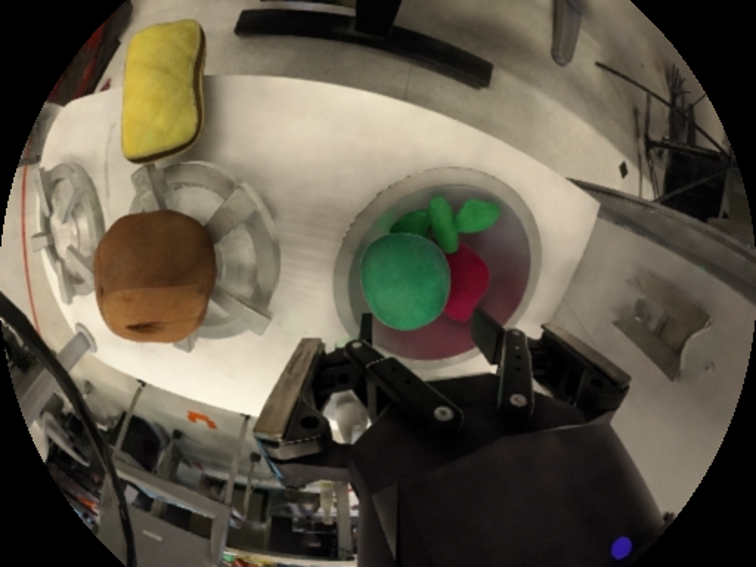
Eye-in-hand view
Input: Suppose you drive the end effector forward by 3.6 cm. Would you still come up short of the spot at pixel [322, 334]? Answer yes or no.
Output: no
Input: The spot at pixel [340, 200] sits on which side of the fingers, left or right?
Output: For the spot at pixel [340, 200], it's left.
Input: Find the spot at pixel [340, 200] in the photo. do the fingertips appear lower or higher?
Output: In the photo, the fingertips appear lower than the spot at pixel [340, 200].
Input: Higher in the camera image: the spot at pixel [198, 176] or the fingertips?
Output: In the camera image, the spot at pixel [198, 176] appears higher than the fingertips.
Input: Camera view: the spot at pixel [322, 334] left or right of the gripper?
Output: Should be left.
